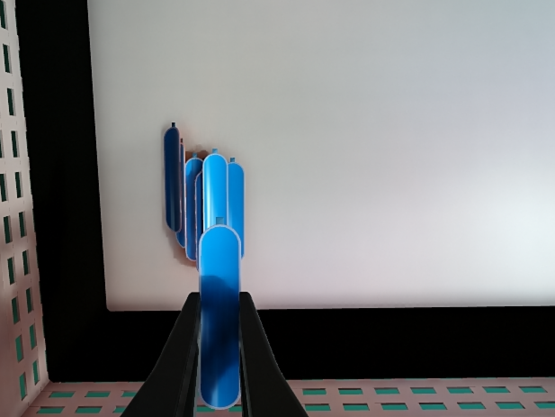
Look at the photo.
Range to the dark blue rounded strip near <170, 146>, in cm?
20.9 centimetres
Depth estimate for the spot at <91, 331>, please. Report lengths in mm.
203 millimetres
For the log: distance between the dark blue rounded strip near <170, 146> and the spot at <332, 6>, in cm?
12.1 centimetres
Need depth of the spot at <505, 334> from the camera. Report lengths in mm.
227 millimetres
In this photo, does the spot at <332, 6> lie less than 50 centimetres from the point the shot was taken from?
yes
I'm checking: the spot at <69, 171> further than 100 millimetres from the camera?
yes
